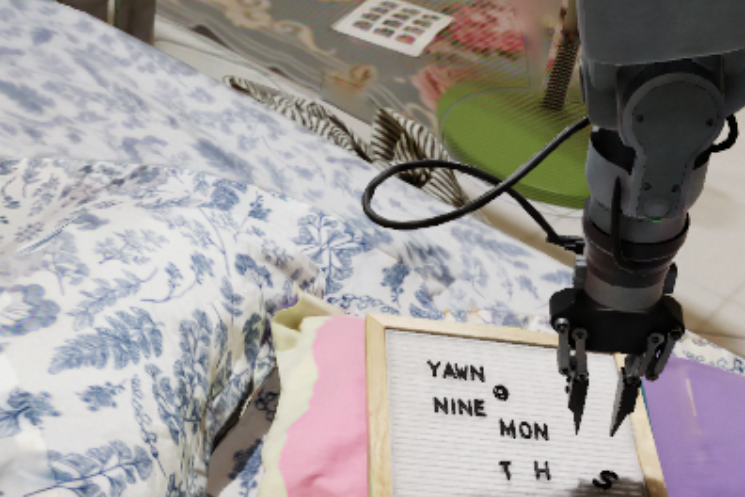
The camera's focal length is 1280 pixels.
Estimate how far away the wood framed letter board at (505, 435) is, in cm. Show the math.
Physical size: about 23.0 cm
Edge pixels: (364, 422), (656, 449)
Size in the image = sqrt((656 - 364)^2 + (449 - 422)^2) = 293 px
Distance from the camera = focal length * physical size / size in the image = 1280 * 23.0 / 293 = 100.5 cm
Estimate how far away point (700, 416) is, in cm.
106.0
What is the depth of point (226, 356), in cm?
105.8
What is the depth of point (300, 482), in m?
0.942
